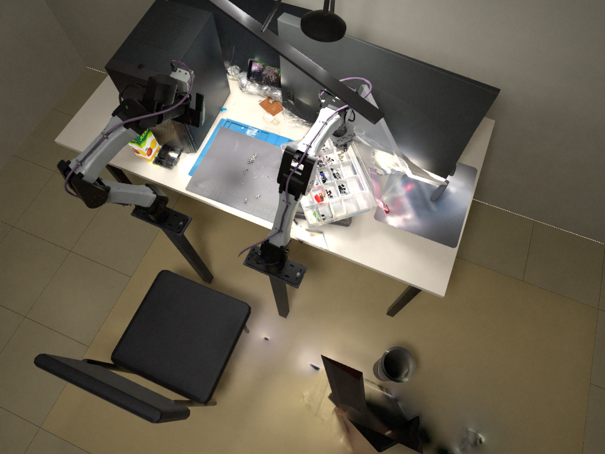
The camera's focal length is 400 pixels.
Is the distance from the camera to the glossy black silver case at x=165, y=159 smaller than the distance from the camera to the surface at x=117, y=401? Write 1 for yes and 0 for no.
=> 0
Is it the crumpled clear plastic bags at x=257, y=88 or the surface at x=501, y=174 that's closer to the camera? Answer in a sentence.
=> The crumpled clear plastic bags at x=257, y=88 are nearer the lens.
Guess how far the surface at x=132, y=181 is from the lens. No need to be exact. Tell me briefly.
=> It's roughly 244 cm from the lens.
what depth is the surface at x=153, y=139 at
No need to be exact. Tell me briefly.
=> Maybe 151 cm.
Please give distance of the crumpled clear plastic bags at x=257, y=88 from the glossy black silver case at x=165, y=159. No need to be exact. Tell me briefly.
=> Straight line: 48 cm.
